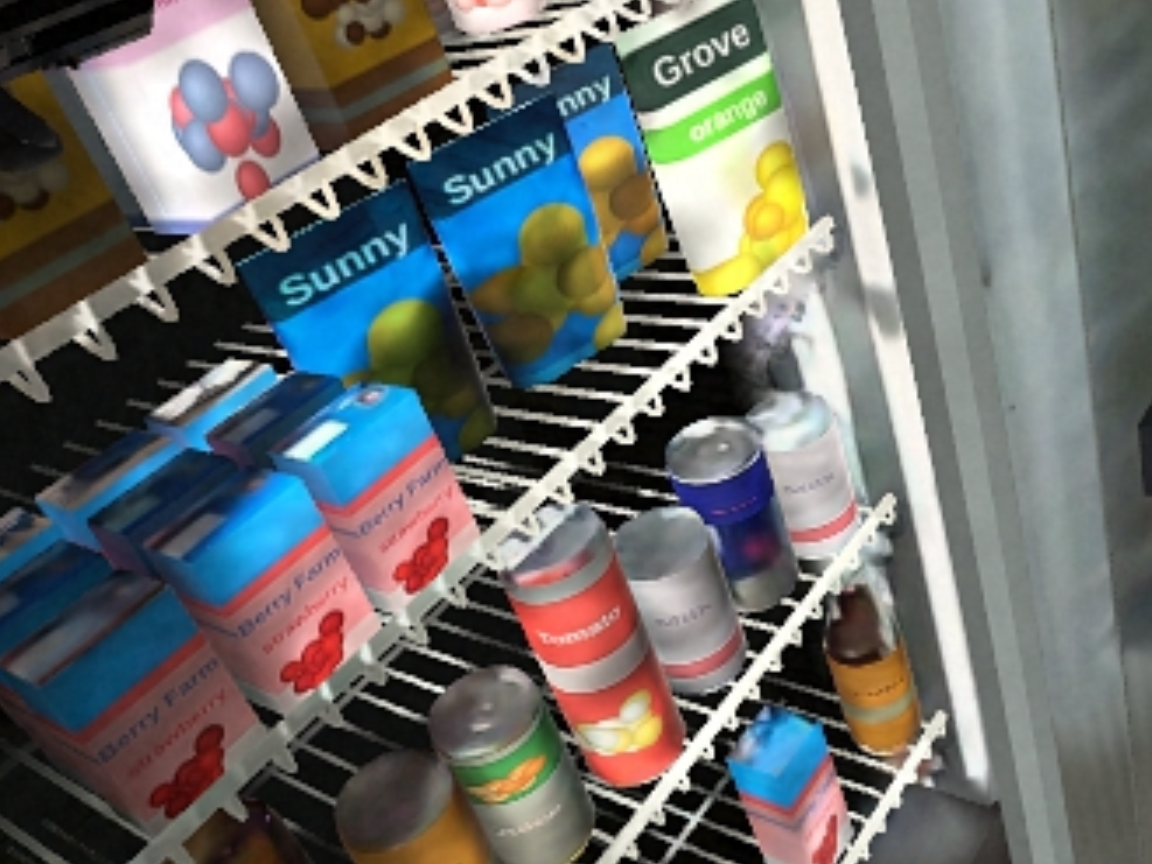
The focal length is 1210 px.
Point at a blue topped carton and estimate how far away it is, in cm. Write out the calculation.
Location: (159, 673)
Edge pixels: (66, 606), (210, 786)
Size in pixels = sqrt((210 - 66)^2 + (786 - 606)^2) = 231 px
True size ≈ 7.2 cm
Depth = focal length * true size / size in pixels = 1210 * 7.2 / 231 = 37.7 cm
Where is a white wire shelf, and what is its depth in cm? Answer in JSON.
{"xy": [449, 578], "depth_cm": 44.7}
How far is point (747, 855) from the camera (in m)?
0.907
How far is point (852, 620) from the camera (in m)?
0.745
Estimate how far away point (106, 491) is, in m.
0.440
